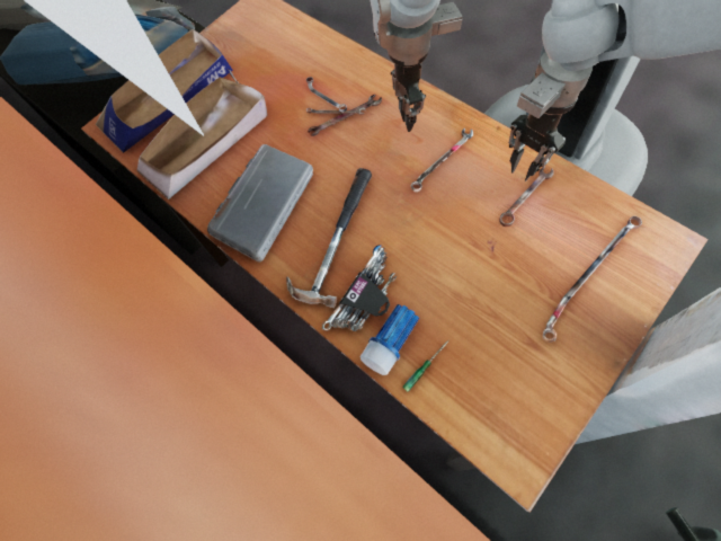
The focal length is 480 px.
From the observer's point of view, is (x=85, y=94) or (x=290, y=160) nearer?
(x=290, y=160)

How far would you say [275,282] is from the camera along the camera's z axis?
93.0cm

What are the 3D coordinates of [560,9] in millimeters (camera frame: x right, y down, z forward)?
(261, -340, 619)

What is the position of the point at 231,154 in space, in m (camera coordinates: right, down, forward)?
(-0.289, -0.259, 1.066)

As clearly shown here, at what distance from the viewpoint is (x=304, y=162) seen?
0.996 m

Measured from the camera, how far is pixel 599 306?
0.857m

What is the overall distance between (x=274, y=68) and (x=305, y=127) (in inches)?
8.25

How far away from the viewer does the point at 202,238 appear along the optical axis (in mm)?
1597

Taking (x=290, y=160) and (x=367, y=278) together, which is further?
(x=290, y=160)

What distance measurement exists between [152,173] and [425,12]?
2.109 feet

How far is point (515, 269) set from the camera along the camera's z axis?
35.39 inches

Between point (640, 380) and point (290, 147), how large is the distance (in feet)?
2.656

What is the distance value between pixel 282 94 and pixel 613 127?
1.114 m

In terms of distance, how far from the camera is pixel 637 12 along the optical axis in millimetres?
582

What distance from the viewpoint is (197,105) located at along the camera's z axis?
1.080 meters

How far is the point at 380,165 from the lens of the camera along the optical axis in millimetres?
1021
